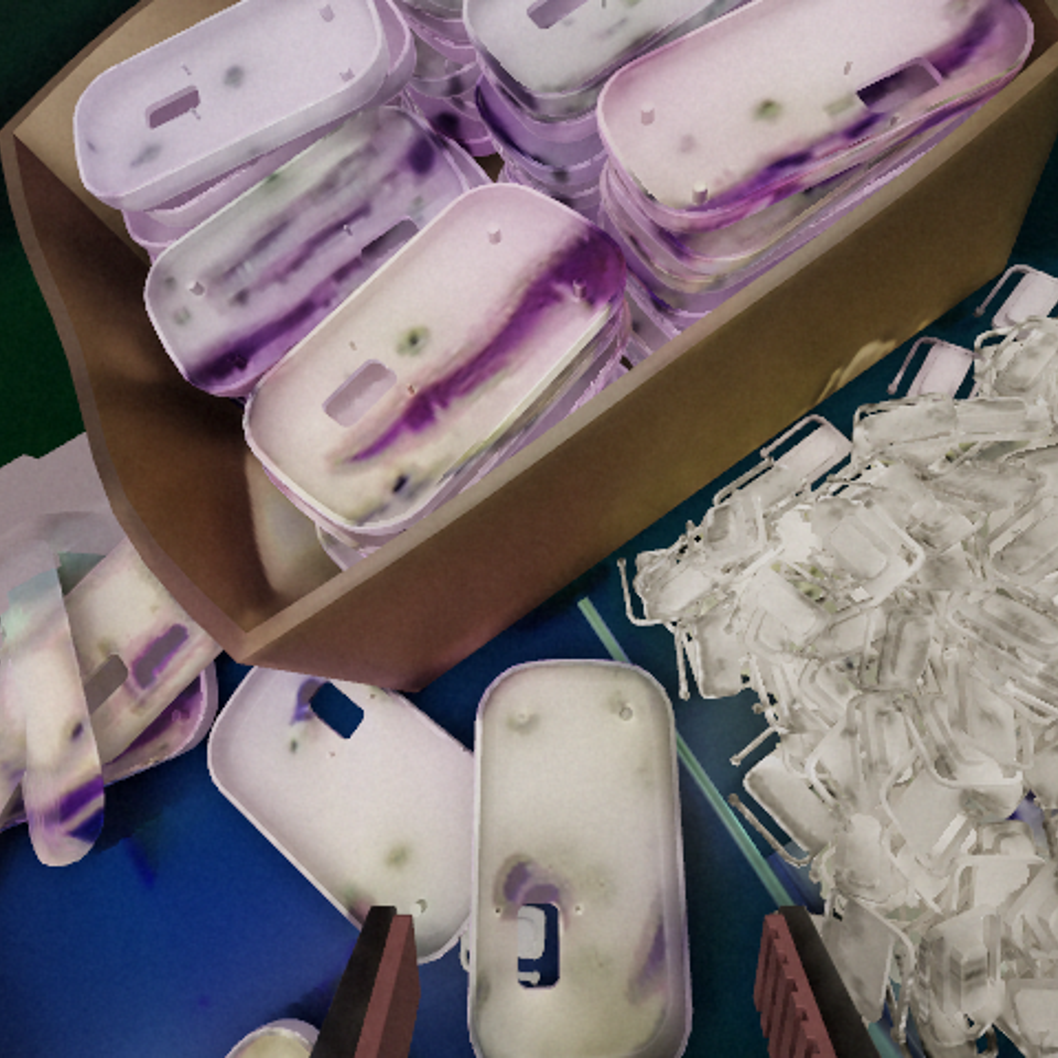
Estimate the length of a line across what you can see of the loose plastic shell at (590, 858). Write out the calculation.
Real size ~ 4.8 cm
Opposite edges: (471, 858), (682, 858)
Size in the image = 682 - 471 = 211 px
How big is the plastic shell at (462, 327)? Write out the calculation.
Real size ~ 8.9 cm
Opposite edges: (297, 493), (577, 213)
Size in the image = sqrt((577 - 297)**2 + (493 - 213)**2) = 396 px
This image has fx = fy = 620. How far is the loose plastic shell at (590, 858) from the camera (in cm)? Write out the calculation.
Depth = focal length * real size / size in the image = 620 * 4.8 / 211 = 14.1 cm
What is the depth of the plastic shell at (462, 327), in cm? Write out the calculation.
Depth = focal length * real size / size in the image = 620 * 8.9 / 396 = 13.9 cm
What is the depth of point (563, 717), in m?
0.154
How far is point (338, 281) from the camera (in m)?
0.163
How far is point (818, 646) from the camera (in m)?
0.146
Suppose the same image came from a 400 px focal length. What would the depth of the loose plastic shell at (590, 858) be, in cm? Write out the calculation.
Depth = focal length * real size / size in the image = 400 * 4.8 / 211 = 9.1 cm
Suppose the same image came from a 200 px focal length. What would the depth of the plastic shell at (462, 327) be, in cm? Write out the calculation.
Depth = focal length * real size / size in the image = 200 * 8.9 / 396 = 4.5 cm
